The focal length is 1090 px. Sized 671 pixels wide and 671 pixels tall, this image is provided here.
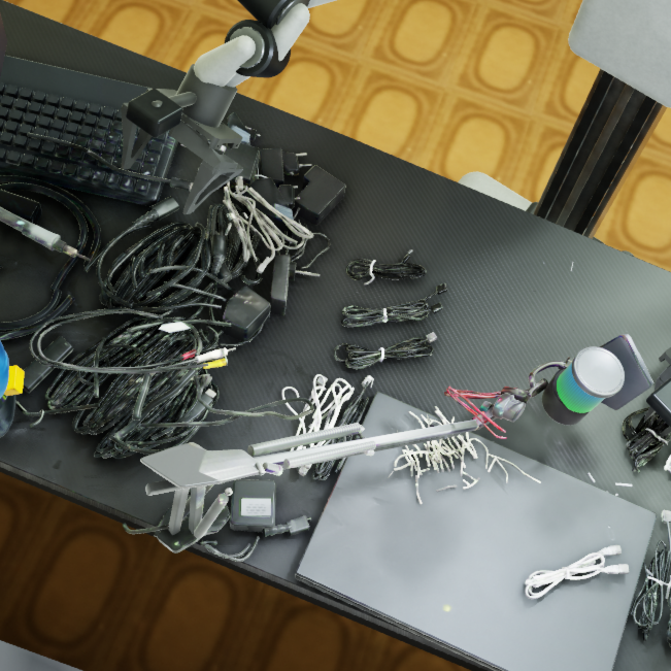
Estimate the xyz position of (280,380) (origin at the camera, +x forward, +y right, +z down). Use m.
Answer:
(1.339, -0.067, 0.055)

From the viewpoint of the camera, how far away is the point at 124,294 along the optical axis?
1345 mm

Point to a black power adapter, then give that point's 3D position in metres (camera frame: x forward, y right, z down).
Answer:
[259,504], at (1.237, -0.086, 0.191)

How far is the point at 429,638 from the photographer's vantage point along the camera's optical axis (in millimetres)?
1206

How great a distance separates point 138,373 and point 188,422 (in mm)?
78

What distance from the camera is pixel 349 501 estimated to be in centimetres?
125.4

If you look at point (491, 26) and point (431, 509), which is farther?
point (491, 26)

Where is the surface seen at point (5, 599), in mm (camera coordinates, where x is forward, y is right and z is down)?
(1891, -567, 454)

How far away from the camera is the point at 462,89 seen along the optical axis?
2490 mm

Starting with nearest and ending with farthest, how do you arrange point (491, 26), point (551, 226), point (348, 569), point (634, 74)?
point (348, 569), point (634, 74), point (551, 226), point (491, 26)

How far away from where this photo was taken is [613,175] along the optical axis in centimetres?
165.6

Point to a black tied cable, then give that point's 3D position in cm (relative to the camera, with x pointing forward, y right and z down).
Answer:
(645, 439), at (131.4, 37.3, 12.5)

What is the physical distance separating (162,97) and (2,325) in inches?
14.86

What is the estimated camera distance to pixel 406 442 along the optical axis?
109.2 cm

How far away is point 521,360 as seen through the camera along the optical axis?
4.536 feet

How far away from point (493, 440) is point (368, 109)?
1282mm

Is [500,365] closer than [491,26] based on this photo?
Yes

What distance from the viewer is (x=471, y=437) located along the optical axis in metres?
1.304

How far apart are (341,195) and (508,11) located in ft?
4.468
